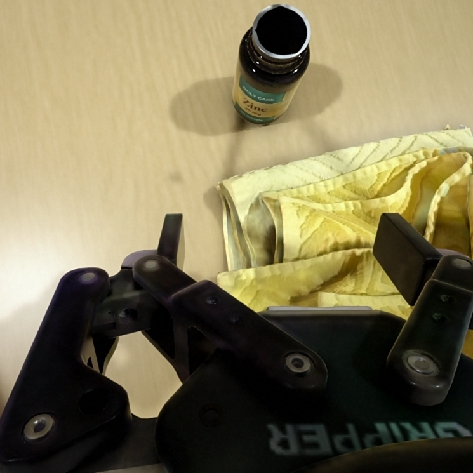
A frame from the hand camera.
Operator: Work out how far the dark brown bottle is from the camera's viewpoint.
Robot: Roughly 24.8 centimeters from the viewpoint.
Operator: What's the minimum gripper opening that fits around the dark brown bottle?
Robot: Approximately 4.5 centimeters.
Operator: Measure the dark brown bottle for me, longest side.
Robot: Estimated 8.7 centimeters.
